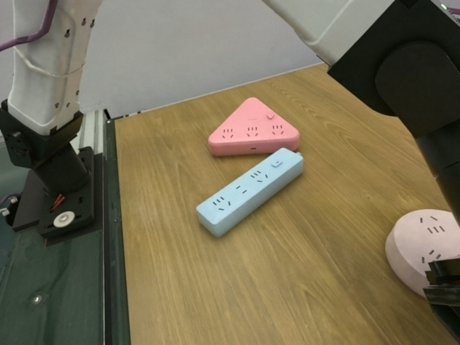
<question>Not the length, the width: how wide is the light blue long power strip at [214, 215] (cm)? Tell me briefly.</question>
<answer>4.9 cm wide.</answer>
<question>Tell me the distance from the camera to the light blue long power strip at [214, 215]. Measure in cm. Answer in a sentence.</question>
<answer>That's 35.2 cm.</answer>
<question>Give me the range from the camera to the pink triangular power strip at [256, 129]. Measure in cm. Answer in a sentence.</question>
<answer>It's about 47.5 cm away.</answer>
